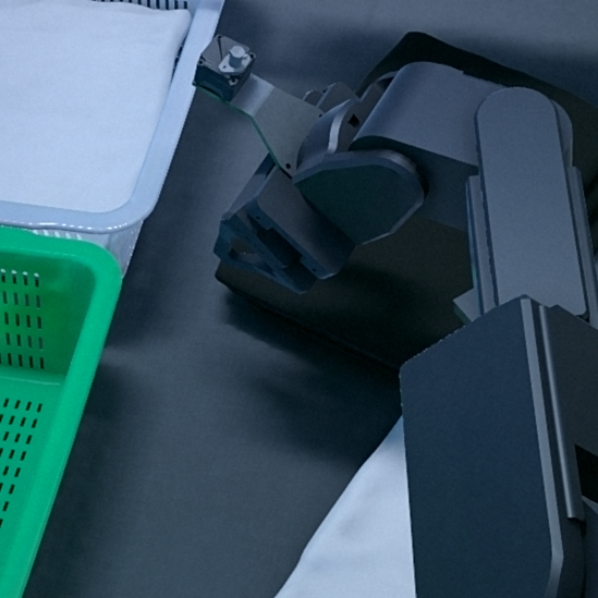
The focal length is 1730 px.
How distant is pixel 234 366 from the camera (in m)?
1.138

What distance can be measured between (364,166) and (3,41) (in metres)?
0.480

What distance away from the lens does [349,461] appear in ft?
3.570

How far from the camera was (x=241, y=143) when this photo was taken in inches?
50.09

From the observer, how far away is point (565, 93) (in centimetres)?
123.4

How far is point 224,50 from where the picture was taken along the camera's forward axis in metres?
0.959

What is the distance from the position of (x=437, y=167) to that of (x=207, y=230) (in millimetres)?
354

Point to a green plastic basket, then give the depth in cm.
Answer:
(66, 346), 110.6 cm

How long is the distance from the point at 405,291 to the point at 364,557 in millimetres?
191

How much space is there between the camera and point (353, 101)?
94.9 cm

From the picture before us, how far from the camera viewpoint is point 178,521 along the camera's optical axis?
3.483ft

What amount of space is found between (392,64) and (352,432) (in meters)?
0.300

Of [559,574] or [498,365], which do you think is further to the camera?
[498,365]

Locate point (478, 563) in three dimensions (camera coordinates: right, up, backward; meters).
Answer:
(0.074, -0.110, -0.720)

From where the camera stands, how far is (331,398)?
1120 millimetres

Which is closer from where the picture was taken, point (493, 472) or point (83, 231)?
point (493, 472)

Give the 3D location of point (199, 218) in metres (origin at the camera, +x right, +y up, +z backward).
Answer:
(-0.070, 0.057, -1.224)

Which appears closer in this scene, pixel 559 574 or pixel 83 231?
pixel 559 574
